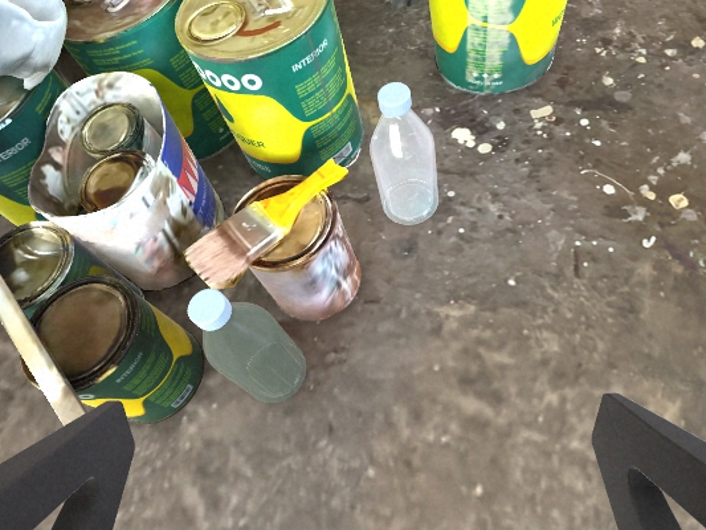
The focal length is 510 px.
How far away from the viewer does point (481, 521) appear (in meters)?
0.455

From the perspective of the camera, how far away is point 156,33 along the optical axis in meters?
0.571

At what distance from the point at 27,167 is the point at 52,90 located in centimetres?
8.7

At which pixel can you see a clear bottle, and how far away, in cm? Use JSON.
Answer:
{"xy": [402, 139], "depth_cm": 50.5}

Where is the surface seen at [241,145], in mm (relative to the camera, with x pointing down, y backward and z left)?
(-150, -648, 139)

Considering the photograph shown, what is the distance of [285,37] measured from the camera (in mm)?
508

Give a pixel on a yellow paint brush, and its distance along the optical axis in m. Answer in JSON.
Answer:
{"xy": [277, 220], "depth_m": 0.476}

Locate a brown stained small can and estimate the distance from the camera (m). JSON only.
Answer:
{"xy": [327, 282], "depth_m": 0.517}

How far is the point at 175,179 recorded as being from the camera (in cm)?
52.8

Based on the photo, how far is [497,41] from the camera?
0.620m

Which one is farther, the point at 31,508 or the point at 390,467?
the point at 390,467

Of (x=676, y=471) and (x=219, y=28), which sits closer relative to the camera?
(x=676, y=471)

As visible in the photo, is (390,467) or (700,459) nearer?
(700,459)

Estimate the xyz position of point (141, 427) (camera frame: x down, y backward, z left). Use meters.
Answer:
(0.174, -0.558, 0.227)

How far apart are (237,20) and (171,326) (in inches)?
12.63

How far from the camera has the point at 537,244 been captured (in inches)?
22.56

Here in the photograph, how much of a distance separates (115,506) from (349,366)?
449 mm

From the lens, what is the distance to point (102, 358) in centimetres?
45.5

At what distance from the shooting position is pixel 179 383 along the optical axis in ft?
1.751

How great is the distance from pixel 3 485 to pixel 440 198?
0.586 metres

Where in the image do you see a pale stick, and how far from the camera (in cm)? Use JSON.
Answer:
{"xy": [52, 386], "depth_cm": 43.6}
